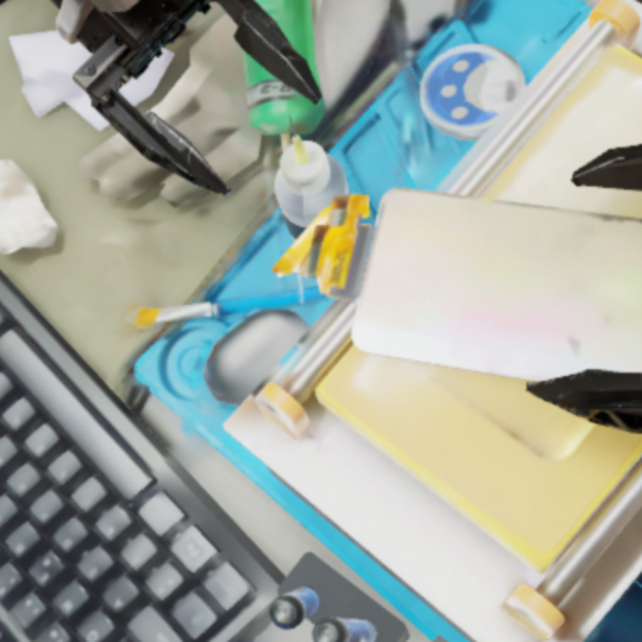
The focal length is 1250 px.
**Work out how far the black keyboard seen at x=83, y=615 is from the camera's viewpoint. I need it in inches. Number only.**
22.9

**Work out how far the spot at pixel x=100, y=17 is from the camera's viewpoint. I need it in inches. Number only.**
22.6

**Work out how far the spot at pixel x=263, y=231 is from the camera's viewpoint. I need it in inches. Number only.**
25.8

**Work out how far the spot at pixel x=509, y=488 is from the camera's viewpoint. I need it in inches. Number only.**
18.8

**Work out how far the spot at pixel x=586, y=51 is from the camera's viewpoint. I need it in inches. Number only.**
21.2

**Work out how far the spot at pixel x=151, y=337 is from the camera's viewpoint. I need it in inches. Number only.**
25.5

**Checking: how far is the spot at pixel x=143, y=38 from my camera right now in inches? Number only.**
22.4

